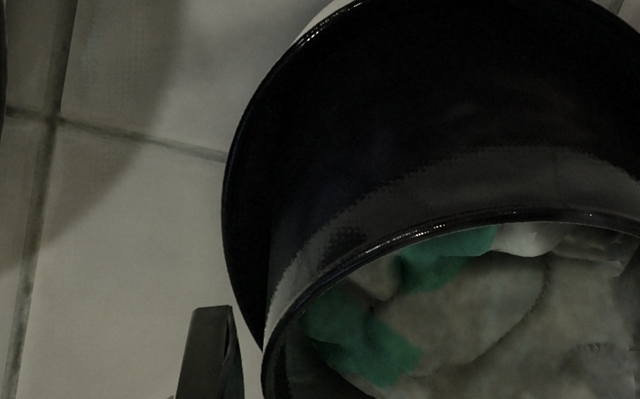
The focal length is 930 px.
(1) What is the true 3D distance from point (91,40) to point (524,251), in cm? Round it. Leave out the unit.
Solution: 10
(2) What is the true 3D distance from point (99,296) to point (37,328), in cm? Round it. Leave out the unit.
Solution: 2
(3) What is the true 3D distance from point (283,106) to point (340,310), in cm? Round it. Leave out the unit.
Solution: 6
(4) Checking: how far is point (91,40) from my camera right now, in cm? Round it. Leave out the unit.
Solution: 20
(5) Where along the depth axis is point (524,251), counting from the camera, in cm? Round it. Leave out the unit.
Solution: 15
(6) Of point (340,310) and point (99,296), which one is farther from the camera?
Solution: point (99,296)
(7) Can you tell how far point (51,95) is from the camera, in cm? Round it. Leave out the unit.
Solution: 20
